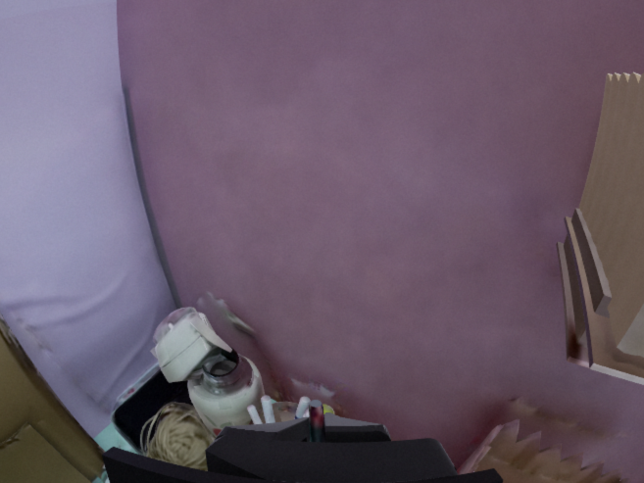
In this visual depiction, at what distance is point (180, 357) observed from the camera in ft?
0.912

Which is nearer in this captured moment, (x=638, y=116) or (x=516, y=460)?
(x=638, y=116)

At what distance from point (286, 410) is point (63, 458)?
0.926 ft

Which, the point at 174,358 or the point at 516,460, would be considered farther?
the point at 174,358

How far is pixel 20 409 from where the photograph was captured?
0.207m

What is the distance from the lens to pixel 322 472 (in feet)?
0.236

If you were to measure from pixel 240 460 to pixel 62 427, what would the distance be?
0.356 metres

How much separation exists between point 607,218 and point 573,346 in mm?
48

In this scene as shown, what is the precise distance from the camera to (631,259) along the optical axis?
0.062 m

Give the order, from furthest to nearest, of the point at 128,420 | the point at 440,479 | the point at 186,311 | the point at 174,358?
the point at 128,420 → the point at 186,311 → the point at 174,358 → the point at 440,479

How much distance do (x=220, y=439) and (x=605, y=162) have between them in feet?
0.566

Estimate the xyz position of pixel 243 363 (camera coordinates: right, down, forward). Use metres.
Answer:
(-0.081, 0.124, 0.310)

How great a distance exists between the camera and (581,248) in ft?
0.339

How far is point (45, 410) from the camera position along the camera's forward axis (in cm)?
23.2

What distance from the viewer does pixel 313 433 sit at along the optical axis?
15.0cm

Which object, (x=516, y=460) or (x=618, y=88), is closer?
(x=618, y=88)

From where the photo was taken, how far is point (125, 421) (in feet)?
1.093

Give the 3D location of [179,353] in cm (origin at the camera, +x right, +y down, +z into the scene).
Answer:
(-13.6, 10.6, 27.9)

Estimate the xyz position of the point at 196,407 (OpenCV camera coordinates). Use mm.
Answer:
(-133, 172, 293)

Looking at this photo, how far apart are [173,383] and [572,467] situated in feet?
1.500

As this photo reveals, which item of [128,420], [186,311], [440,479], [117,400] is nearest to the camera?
[440,479]

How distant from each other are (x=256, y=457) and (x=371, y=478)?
33mm

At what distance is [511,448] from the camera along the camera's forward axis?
169mm
